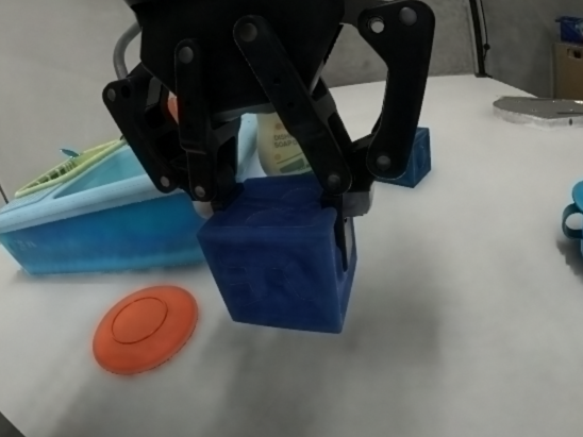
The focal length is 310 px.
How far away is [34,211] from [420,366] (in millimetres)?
357

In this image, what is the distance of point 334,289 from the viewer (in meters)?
0.114

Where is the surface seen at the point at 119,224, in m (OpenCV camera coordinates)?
(-0.156, 0.006, 0.254)

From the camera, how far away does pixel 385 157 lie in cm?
9.7

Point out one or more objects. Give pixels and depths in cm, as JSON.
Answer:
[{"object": "blue block", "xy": [283, 236], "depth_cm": 10.7}, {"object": "light blue toy sink", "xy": [100, 184], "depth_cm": 35.2}, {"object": "yellow green dish rack", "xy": [102, 153], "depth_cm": 37.3}, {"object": "grey metal plate", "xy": [534, 114], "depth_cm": 40.9}, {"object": "orange plate", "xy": [137, 332], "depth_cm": 20.3}, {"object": "grey toy faucet", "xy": [120, 50], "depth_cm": 34.8}]

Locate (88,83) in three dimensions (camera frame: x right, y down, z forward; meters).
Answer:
(-0.593, -0.403, 0.725)

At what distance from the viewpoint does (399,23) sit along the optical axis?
2.92 inches

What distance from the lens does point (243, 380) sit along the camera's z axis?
168 mm

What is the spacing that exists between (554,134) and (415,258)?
1.321ft

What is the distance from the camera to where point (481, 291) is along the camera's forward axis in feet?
0.604

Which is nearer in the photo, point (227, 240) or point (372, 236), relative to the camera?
point (227, 240)

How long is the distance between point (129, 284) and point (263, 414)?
197mm

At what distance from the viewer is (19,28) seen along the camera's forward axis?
463mm

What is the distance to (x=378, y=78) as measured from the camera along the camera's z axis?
104.1cm

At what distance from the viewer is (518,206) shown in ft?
0.821

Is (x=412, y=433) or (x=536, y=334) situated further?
(x=536, y=334)

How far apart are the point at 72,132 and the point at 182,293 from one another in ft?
2.422

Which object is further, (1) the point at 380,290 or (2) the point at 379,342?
(1) the point at 380,290
